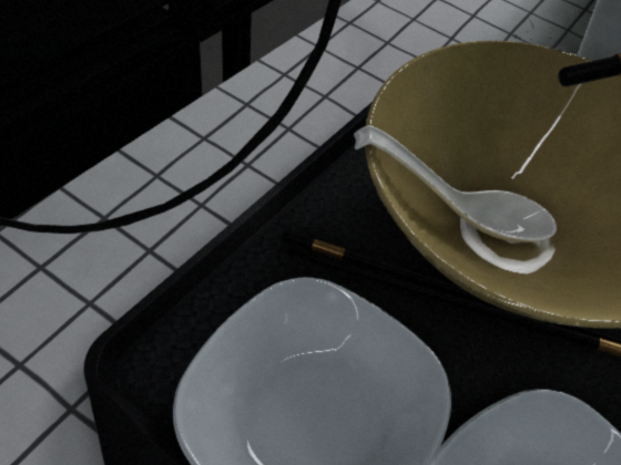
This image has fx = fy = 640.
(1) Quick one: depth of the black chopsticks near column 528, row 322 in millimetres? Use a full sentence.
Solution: Looking through the camera, the black chopsticks near column 528, row 322 is about 382mm away.
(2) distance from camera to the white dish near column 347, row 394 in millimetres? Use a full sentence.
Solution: The camera sees the white dish near column 347, row 394 at a depth of 346mm.
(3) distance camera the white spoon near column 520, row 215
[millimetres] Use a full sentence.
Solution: The distance between the lens and the white spoon near column 520, row 215 is 421mm.
